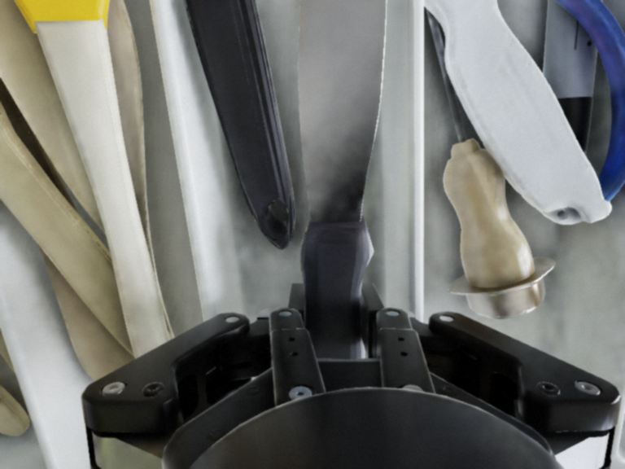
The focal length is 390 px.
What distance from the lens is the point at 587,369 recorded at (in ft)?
0.666

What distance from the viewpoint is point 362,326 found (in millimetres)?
174

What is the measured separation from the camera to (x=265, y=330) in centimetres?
14.2

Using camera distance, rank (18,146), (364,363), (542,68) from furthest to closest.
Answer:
(542,68)
(18,146)
(364,363)

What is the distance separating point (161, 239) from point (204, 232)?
0.057 metres

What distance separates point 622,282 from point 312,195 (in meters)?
0.147

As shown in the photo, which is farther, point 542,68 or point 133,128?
point 542,68

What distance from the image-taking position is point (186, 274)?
21.6 cm

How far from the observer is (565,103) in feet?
0.572

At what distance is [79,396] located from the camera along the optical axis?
0.702 feet

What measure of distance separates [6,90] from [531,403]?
0.205 metres

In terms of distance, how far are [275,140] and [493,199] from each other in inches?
4.02

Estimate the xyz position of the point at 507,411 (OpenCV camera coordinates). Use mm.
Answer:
(60, 54, 120)

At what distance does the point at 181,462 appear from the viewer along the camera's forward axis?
77 mm

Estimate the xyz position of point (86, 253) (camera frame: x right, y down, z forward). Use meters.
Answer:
(-0.100, 0.008, 0.173)

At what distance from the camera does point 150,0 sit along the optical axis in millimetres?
140

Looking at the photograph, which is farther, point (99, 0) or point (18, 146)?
point (18, 146)
